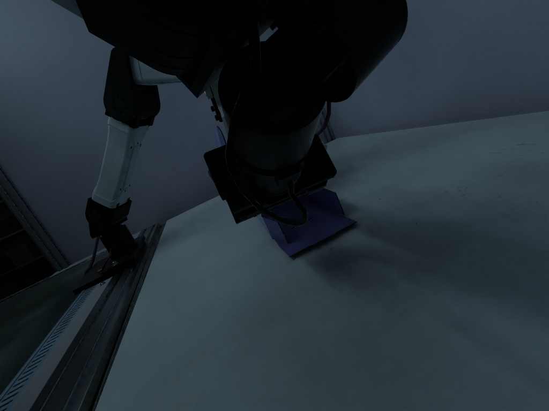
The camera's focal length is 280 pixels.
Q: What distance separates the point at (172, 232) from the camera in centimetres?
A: 76.1 centimetres.
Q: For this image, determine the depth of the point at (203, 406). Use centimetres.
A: 20.0 centimetres.
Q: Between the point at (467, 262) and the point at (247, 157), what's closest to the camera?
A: The point at (247, 157).
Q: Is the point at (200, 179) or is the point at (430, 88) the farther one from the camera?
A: The point at (200, 179).
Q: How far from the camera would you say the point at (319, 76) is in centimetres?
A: 14.6 centimetres.
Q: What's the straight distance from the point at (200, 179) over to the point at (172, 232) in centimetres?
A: 31.4 centimetres.
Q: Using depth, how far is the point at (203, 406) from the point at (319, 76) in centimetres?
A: 22.8 centimetres.
